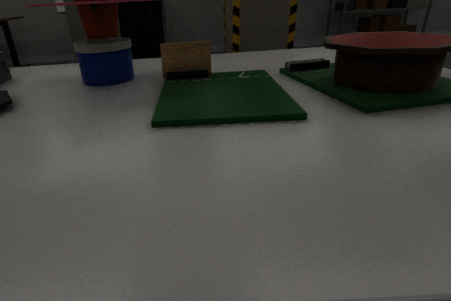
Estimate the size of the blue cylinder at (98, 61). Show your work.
Actual size: about 8.0 cm
Endpoints: (79, 63), (131, 58)
Size in pixels = sqrt((131 - 79)^2 + (63 - 58)^2) = 52 px
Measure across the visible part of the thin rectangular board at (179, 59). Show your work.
Actual size: about 7.2 cm
Endpoints: (161, 61), (210, 57)
Size in pixels = sqrt((210 - 161)^2 + (61 - 57)^2) = 49 px
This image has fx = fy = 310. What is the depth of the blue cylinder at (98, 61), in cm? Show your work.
Distance from the camera = focal length * actual size / size in pixels = 310 * 8.0 / 52 = 47.7 cm
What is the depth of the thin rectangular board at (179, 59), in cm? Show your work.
Distance from the camera = focal length * actual size / size in pixels = 310 * 7.2 / 49 = 45.6 cm
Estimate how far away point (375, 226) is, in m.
0.161
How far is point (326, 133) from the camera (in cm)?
26.9
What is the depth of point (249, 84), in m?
0.400
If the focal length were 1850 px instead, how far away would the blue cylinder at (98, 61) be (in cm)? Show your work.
Distance from the camera = focal length * actual size / size in pixels = 1850 * 8.0 / 52 = 284.6 cm
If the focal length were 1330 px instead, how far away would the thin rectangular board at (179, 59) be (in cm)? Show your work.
Distance from the camera = focal length * actual size / size in pixels = 1330 * 7.2 / 49 = 195.4 cm
